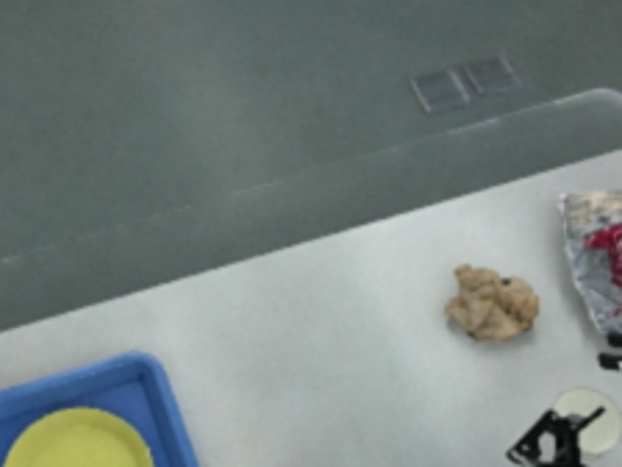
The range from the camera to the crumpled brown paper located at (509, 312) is 118cm.
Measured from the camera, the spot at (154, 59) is 236cm away.
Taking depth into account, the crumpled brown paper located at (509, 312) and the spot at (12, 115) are 150cm apart.
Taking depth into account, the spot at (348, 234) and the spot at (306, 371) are 22cm apart.
